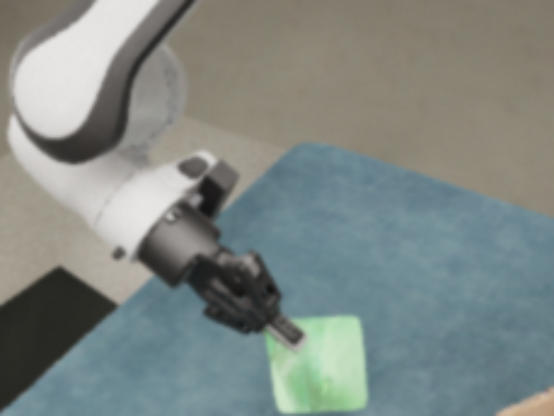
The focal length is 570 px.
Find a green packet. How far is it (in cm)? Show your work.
Pixel: (327, 349)
Edges: (312, 317), (319, 410)
Apparent size = sqrt((319 - 312)^2 + (410 - 317)^2) = 93 px
Real size ≈ 8.8 cm
Depth = focal length * real size / apparent size = 570 * 8.8 / 93 = 53.9 cm
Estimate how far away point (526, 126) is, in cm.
194.5
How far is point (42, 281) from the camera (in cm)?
191.9
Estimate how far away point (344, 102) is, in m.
2.256
